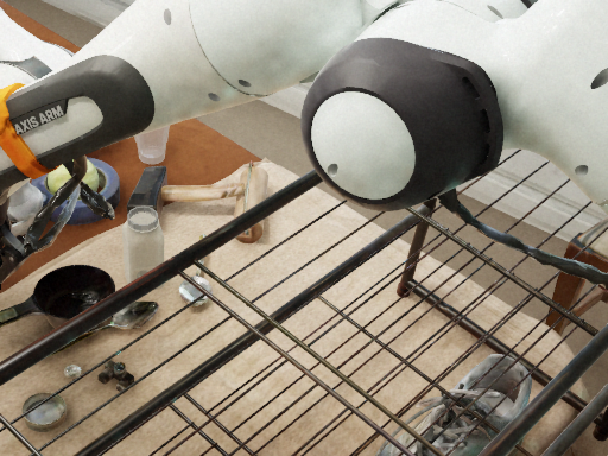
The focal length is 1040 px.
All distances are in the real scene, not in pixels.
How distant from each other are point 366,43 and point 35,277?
76.8 centimetres

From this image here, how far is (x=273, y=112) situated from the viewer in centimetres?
296.6

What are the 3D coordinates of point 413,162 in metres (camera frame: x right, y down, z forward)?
(0.062, -0.037, 0.590)

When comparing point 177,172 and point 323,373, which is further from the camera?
point 177,172

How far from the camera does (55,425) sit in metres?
1.087

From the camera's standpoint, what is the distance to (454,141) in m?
0.585

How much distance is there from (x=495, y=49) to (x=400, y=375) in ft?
2.106

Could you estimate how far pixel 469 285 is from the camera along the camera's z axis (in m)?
1.313

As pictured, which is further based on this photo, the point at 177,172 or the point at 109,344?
the point at 177,172

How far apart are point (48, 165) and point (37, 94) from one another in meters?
0.058

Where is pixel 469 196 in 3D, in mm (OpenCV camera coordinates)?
(436, -83, 2751)

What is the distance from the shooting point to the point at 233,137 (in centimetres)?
285.3

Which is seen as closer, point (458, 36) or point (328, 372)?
point (458, 36)

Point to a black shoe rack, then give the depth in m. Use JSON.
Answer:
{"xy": [525, 419], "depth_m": 0.766}

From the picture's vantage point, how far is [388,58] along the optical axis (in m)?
0.588

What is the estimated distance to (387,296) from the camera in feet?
4.220

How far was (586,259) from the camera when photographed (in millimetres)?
1916

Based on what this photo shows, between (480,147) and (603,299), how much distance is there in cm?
166.3
